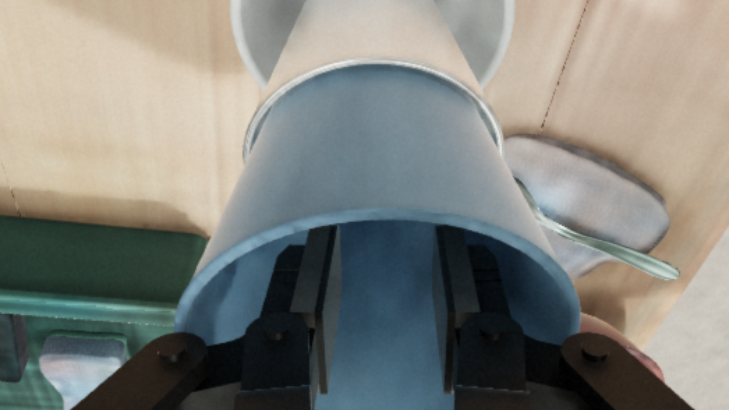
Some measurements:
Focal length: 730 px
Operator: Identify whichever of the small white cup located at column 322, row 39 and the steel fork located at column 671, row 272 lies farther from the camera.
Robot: Probably the steel fork.
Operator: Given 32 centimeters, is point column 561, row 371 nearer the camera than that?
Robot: yep
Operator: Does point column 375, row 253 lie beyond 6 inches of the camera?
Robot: yep
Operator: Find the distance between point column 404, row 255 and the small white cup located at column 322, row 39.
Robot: About 6.4 centimeters.
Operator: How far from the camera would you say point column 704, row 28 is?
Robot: 36.0 centimeters from the camera.
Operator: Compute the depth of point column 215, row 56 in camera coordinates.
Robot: Roughly 37.6 centimeters.
